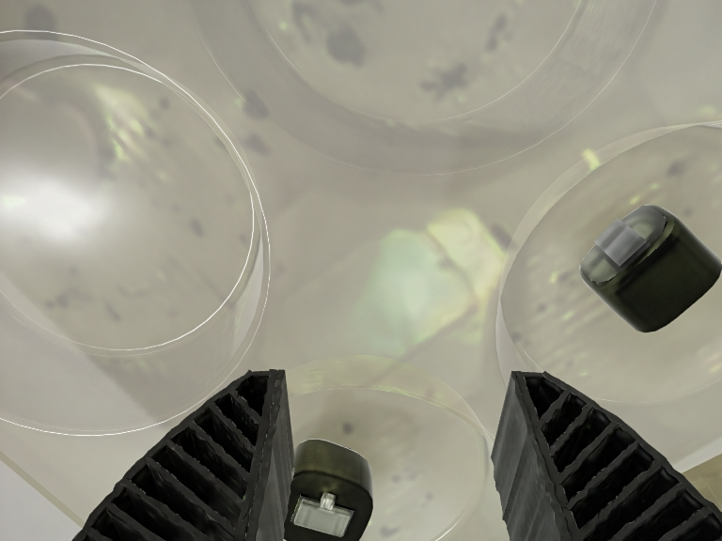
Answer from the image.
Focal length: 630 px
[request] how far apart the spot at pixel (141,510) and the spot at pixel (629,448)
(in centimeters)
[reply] roughly 7.1 centimeters
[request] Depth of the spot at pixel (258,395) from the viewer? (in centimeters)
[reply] roughly 10.7 centimeters
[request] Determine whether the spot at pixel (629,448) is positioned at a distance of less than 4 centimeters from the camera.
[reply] no
